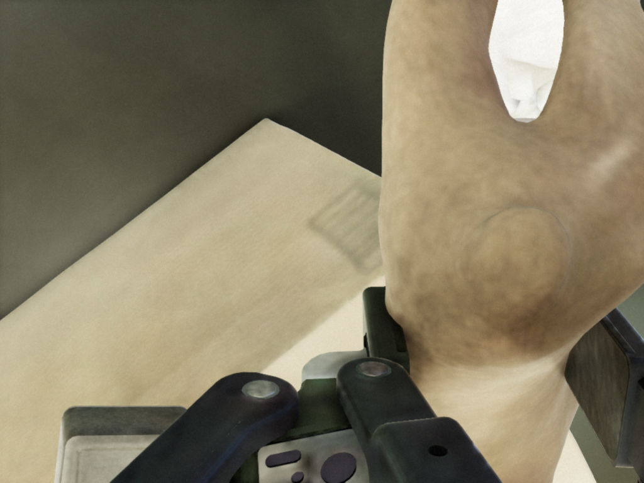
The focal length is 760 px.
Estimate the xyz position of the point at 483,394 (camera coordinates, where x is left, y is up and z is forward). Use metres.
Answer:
(-0.032, -0.030, 0.150)

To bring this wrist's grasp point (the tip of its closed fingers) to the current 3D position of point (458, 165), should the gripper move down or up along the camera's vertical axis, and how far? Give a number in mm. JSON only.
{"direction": "up", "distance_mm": 32}

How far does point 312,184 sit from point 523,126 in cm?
30.3

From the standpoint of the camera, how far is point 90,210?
544mm

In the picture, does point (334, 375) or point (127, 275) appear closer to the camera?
point (334, 375)

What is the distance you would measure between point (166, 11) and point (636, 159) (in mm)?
443

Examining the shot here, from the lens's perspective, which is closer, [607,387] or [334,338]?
[607,387]

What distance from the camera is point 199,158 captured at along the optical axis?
1.843 ft

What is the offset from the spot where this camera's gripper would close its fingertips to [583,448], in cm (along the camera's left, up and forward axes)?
(-24.8, -20.6, 65.3)

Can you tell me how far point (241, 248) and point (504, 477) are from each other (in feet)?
0.91

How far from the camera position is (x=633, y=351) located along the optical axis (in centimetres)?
13.4

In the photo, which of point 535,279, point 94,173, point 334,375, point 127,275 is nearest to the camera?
point 535,279

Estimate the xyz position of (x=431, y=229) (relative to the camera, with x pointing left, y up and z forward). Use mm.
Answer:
(-19, 2, 132)

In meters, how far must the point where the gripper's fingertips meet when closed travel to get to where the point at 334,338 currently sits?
0.17

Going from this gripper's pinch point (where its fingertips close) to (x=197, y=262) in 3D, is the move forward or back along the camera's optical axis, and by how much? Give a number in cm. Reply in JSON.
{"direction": "forward", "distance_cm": 27.4}

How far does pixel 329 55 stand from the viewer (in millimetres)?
575

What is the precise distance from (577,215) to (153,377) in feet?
0.95

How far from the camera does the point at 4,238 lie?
1.730ft

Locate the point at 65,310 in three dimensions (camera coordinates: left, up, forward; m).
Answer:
(0.165, -0.044, 0.489)

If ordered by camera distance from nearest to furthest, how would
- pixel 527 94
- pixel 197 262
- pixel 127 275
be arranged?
pixel 197 262
pixel 127 275
pixel 527 94

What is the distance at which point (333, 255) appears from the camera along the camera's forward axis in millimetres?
375

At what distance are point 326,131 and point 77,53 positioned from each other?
0.627 ft

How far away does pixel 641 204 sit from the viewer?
0.13 meters

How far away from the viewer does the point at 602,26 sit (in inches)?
5.73

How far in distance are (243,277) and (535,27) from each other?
0.31m

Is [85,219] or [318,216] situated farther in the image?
[85,219]

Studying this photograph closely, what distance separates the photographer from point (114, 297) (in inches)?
18.40
